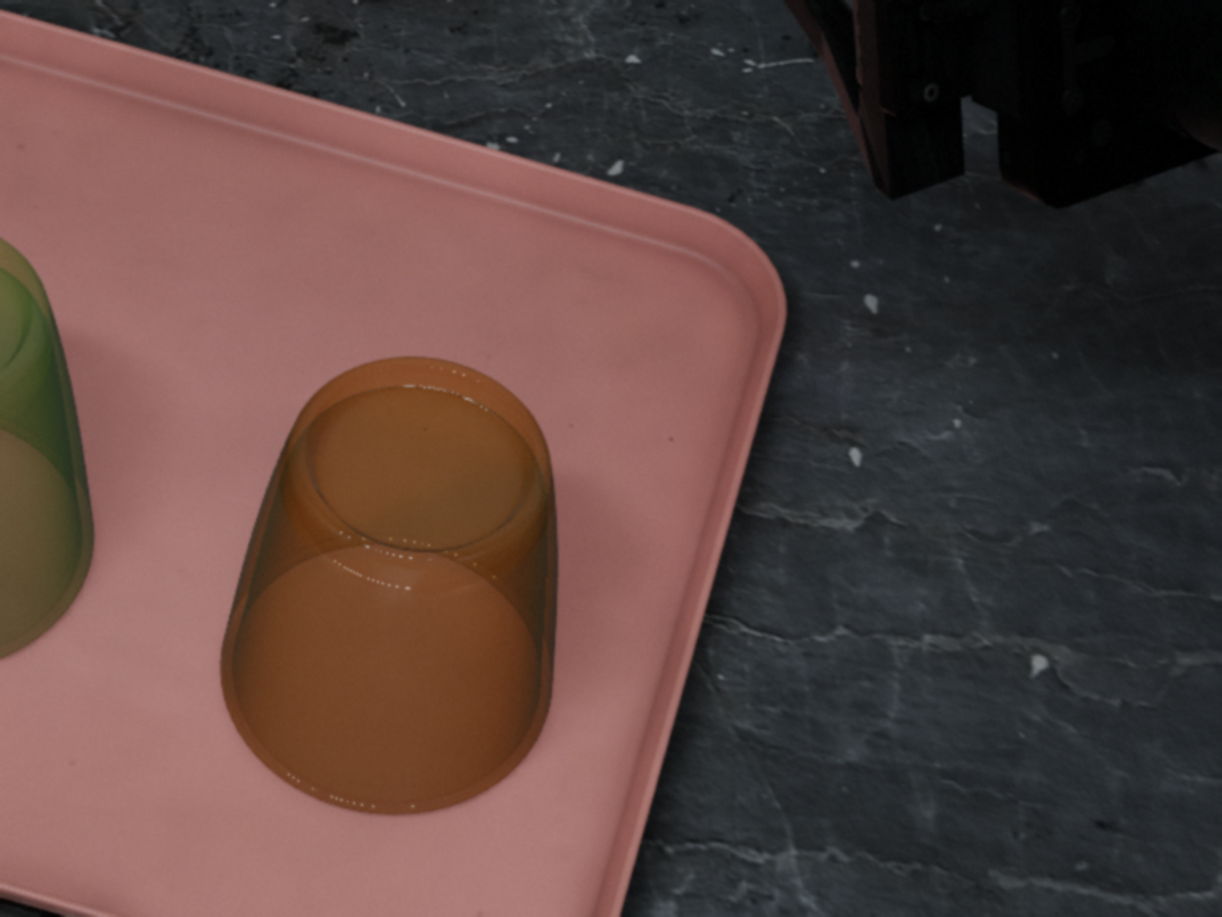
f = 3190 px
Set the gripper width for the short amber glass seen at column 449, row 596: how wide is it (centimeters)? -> 7.7
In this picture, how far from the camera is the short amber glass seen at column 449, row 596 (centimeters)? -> 73.2
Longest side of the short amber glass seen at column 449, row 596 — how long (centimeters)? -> 11.5
